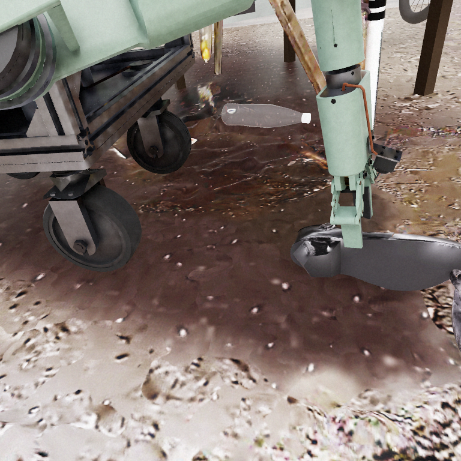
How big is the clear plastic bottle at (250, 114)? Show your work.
Actual size ~ 24.3 cm
Endpoints: (221, 113), (301, 118)
Apparent size = sqrt((301 - 221)**2 + (118 - 113)**2) = 80 px
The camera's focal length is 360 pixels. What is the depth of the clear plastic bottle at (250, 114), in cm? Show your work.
Distance from the camera = focal length * actual size / apparent size = 360 * 24.3 / 80 = 109.3 cm
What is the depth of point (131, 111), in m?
0.493
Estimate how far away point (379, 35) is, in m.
0.566
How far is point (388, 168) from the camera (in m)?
0.422
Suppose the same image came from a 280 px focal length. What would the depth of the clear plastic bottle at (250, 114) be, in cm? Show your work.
Distance from the camera = focal length * actual size / apparent size = 280 * 24.3 / 80 = 85.0 cm
